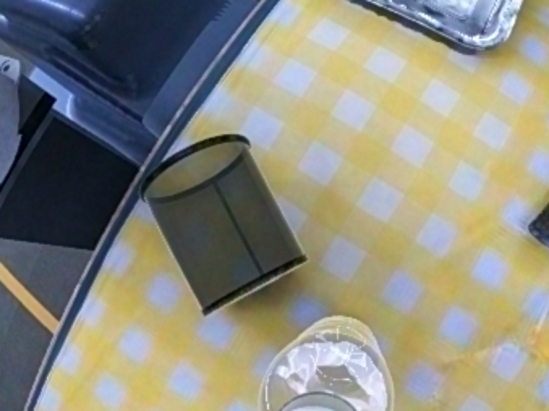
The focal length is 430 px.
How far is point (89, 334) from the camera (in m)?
0.330
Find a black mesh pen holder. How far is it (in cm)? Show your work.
Pixel: (227, 214)
Edge pixels: (183, 149), (259, 288)
Apparent size = sqrt((259 - 183)**2 + (288 - 149)**2) = 158 px
True size ~ 9.8 cm
Distance = focal length * true size / apparent size = 430 * 9.8 / 158 = 26.7 cm
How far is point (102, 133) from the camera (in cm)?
70.1
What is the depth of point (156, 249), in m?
0.334
